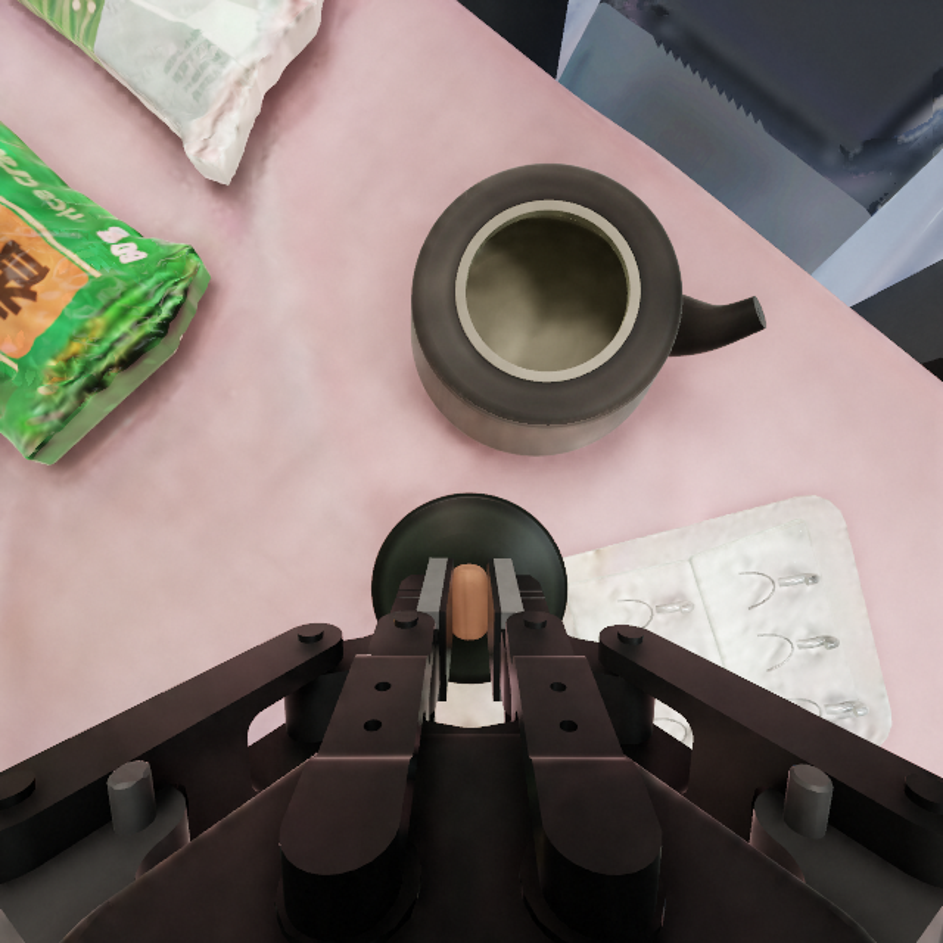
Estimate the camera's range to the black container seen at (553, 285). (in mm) approximately 224 millimeters
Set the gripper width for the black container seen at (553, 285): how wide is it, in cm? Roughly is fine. approximately 9 centimeters
